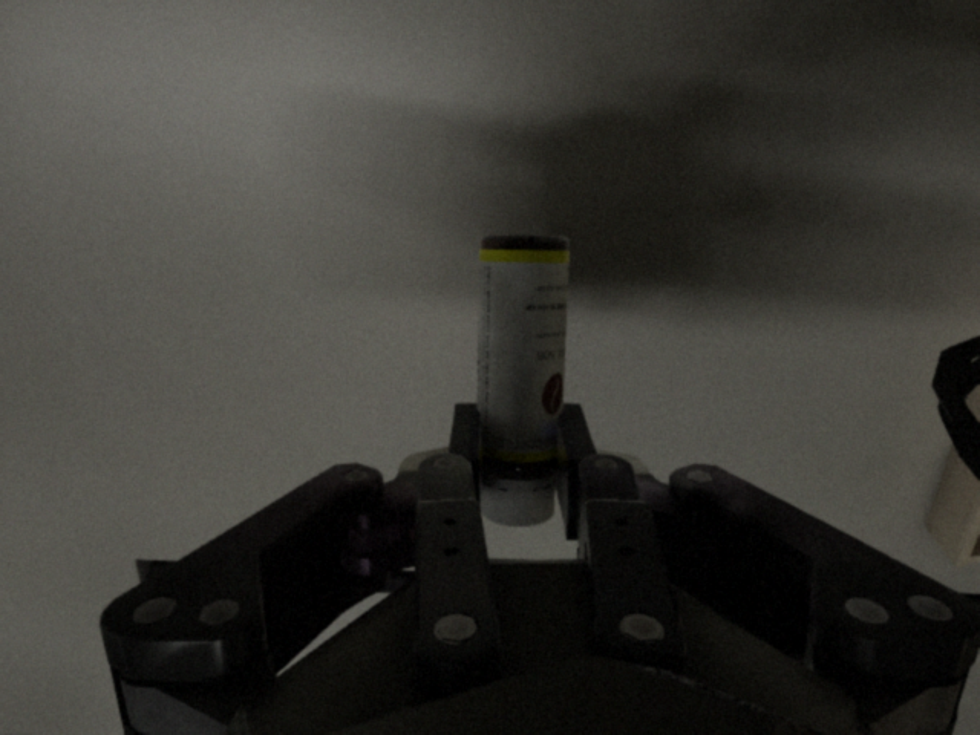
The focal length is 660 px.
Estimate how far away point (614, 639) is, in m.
0.09
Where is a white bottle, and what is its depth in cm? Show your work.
Pixel: (504, 326)
Endpoints: (517, 491), (524, 235)
Apparent size = √((524 - 517)² + (491 - 235)²) = 256 px
Physical size ≈ 6.7 cm
Depth = focal length × physical size / apparent size = 660 × 6.7 / 256 = 17.3 cm
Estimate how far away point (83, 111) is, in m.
0.21
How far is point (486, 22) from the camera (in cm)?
20.8
